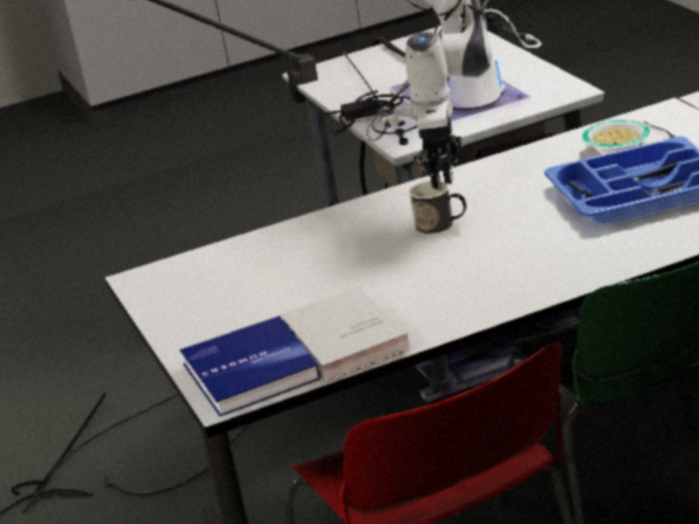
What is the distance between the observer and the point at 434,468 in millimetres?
3047

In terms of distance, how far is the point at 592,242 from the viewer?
3.443 m

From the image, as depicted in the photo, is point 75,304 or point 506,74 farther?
point 75,304

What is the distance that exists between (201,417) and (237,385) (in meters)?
0.091

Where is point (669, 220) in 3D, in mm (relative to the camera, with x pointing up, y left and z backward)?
(89, -690, -3478)

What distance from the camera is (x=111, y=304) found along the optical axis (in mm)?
5187

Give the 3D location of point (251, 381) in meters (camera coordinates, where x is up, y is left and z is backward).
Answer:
(-0.226, 0.187, -3.083)

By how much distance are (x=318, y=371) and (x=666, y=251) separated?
2.620 ft

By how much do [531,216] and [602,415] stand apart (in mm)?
802

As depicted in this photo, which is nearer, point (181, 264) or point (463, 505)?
point (463, 505)

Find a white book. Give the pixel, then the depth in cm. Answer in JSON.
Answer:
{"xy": [353, 346], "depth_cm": 312.8}

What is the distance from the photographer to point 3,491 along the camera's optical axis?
169.76 inches

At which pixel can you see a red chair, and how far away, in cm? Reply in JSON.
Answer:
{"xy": [376, 472], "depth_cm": 300.7}

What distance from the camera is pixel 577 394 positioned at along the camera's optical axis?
3360 millimetres

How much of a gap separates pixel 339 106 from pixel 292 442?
0.903 meters

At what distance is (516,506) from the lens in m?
3.888

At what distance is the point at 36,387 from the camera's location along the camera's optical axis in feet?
15.691

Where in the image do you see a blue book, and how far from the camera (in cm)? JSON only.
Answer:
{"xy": [261, 356], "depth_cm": 316.0}

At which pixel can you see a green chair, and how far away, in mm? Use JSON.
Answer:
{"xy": [654, 326], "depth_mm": 3297}

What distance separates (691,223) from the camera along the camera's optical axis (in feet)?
11.322

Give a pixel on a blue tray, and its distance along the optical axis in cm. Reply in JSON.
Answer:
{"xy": [614, 201], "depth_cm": 353.6}
